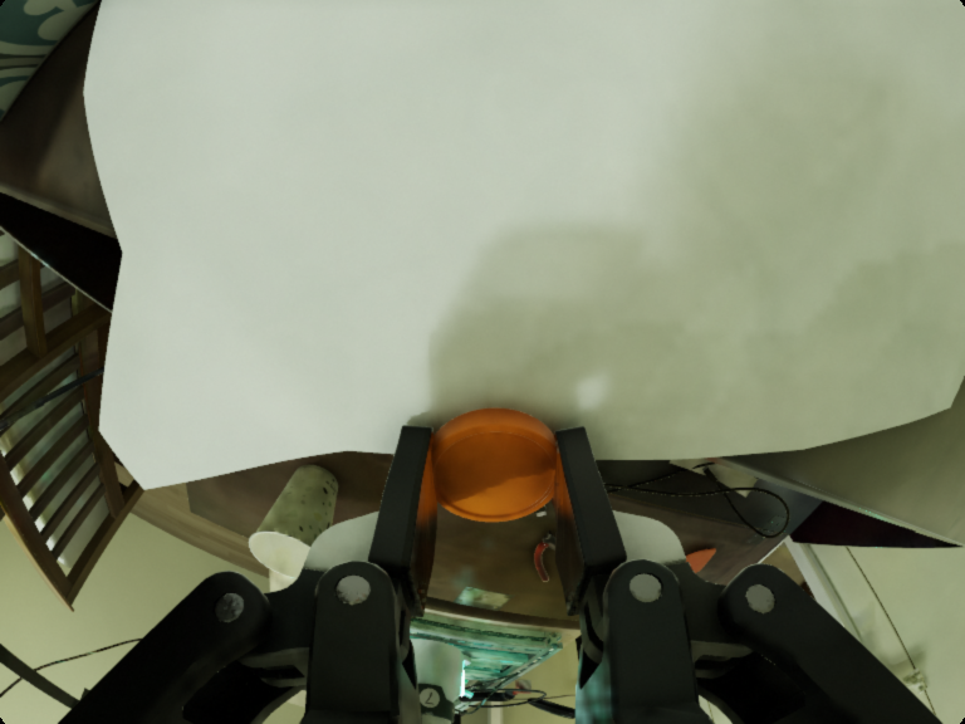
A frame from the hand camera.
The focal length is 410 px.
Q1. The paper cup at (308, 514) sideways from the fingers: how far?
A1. Left 181 millimetres

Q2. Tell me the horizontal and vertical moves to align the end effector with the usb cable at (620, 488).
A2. Right 152 millimetres and down 267 millimetres

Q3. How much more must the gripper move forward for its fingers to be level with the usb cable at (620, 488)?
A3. About 238 millimetres

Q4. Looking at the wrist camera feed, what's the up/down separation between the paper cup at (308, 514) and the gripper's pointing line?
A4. Down 253 millimetres

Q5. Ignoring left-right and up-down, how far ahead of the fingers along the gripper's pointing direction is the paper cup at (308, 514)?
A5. About 182 millimetres

